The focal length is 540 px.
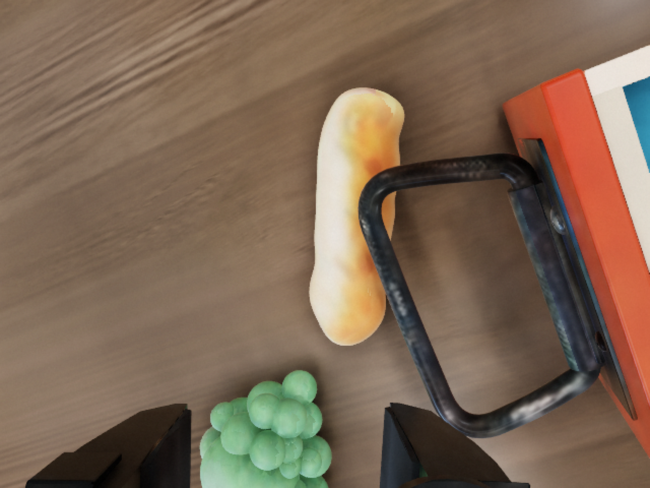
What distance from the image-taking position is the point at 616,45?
0.19m

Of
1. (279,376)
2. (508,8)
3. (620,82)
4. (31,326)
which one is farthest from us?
(31,326)

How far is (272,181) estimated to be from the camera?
23.0 centimetres

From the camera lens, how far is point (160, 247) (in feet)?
0.81

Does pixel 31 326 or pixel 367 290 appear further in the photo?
pixel 31 326

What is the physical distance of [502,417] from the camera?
18.8 cm

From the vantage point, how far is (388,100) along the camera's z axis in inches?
7.57

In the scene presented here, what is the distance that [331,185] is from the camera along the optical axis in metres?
0.20

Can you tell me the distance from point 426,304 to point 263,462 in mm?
93

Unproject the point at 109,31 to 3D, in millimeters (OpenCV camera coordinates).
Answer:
(-93, -92, 231)

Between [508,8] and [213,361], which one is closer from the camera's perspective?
[508,8]

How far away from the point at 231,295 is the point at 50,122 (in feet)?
0.38

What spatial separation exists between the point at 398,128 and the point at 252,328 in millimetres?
112

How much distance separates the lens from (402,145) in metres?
0.22

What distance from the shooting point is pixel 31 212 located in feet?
0.84

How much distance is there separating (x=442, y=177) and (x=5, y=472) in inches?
11.22

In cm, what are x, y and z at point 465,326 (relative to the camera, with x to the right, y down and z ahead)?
(5.9, 3.5, 22.5)

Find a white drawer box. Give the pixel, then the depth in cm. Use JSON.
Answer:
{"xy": [595, 245], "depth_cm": 12.7}
